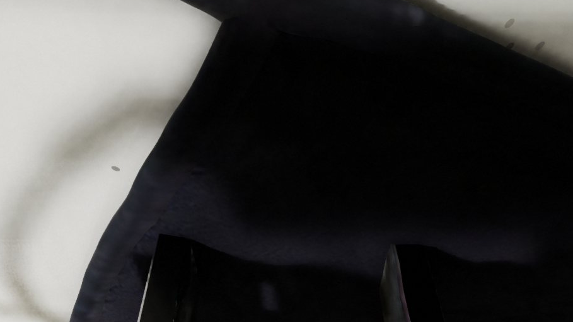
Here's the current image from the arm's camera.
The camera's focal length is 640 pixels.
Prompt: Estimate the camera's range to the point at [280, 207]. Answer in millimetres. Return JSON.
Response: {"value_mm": 122}

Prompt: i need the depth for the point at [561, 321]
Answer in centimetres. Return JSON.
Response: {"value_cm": 16.1}

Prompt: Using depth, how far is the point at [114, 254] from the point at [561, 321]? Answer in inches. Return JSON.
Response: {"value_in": 4.4}

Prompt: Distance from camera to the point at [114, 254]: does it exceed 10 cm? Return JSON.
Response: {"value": true}

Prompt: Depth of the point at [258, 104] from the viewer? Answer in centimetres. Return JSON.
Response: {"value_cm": 10.1}

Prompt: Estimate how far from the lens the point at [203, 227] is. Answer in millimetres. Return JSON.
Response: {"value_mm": 130}

